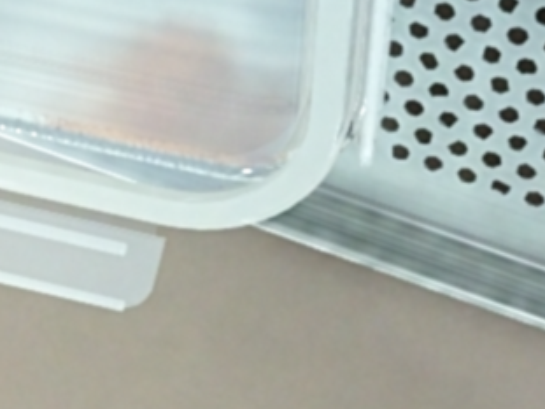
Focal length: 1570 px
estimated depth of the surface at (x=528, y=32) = 33 centimetres
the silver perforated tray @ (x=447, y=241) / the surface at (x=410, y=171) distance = 2 centimetres
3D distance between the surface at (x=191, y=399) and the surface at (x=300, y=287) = 6 centimetres
